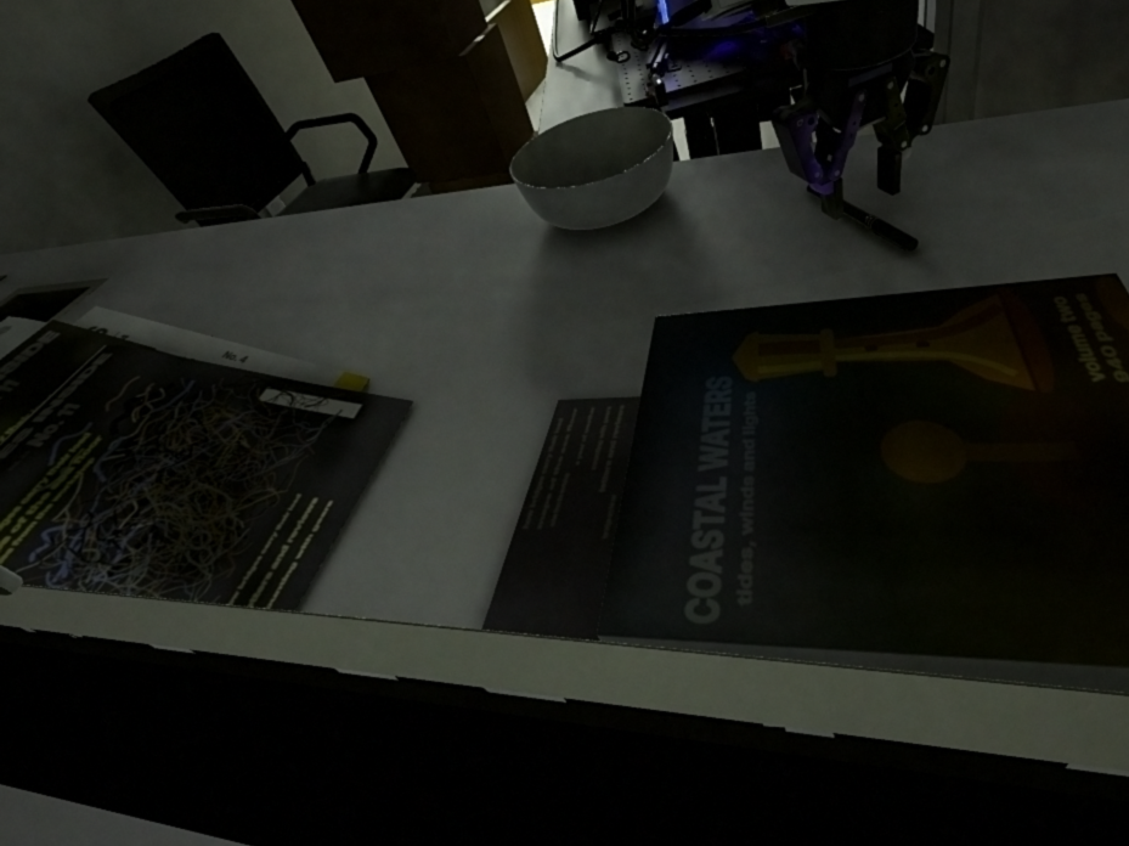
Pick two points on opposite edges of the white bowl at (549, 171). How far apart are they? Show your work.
Actual size ~ 15.3 cm
Edge pixels: (522, 194), (673, 144)
Apparent size = sqrt((673 - 522)**2 + (194 - 144)**2) = 159 px
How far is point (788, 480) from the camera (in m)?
0.280
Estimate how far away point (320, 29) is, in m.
1.772
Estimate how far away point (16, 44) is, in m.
1.427
